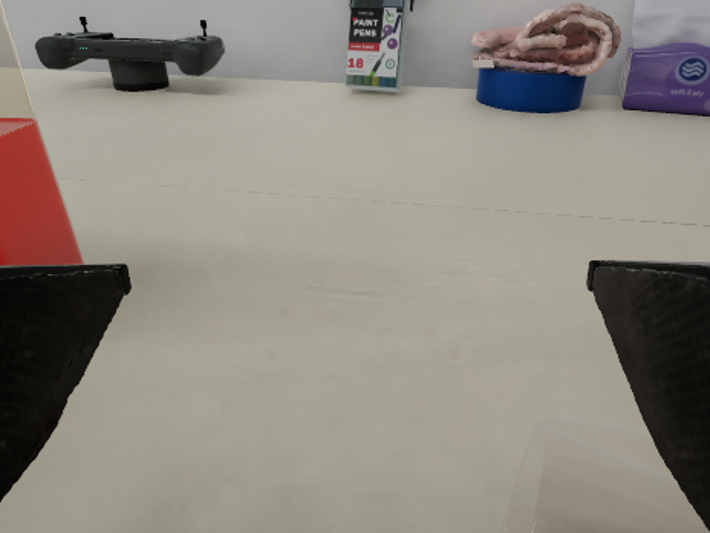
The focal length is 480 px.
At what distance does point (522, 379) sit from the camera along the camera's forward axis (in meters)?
0.17

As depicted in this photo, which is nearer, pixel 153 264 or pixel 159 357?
pixel 159 357

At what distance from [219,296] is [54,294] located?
0.15m

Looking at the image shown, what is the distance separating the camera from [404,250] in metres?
0.25

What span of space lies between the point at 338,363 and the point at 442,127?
330mm

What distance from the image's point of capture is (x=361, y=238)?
0.855 feet

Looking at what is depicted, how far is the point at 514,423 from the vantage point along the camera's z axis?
153 millimetres

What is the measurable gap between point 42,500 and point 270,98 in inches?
19.49

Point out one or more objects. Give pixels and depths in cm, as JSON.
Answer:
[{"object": "pink towel", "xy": [571, 29], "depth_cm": 47.8}, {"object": "blue cylinder", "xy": [498, 95], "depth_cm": 50.7}, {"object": "purple tissue pack", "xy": [674, 43], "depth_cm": 49.1}, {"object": "dark grey game controller", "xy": [198, 62], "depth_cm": 54.4}, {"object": "dark grey cylinder", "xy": [146, 77], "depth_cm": 59.0}, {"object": "marker pen case", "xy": [368, 58], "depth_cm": 56.4}]

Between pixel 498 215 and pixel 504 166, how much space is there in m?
0.09

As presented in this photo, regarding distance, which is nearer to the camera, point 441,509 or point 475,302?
point 441,509

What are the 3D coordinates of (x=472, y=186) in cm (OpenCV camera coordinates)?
(8.1, -5.5, 32.2)

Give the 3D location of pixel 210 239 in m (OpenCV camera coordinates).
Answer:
(-0.076, -0.015, 0.262)

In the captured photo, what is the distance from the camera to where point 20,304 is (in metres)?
0.07

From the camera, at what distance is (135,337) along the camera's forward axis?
19.5 centimetres

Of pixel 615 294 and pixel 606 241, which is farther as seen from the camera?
pixel 606 241

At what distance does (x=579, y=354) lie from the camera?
179 millimetres

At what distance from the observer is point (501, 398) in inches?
6.38
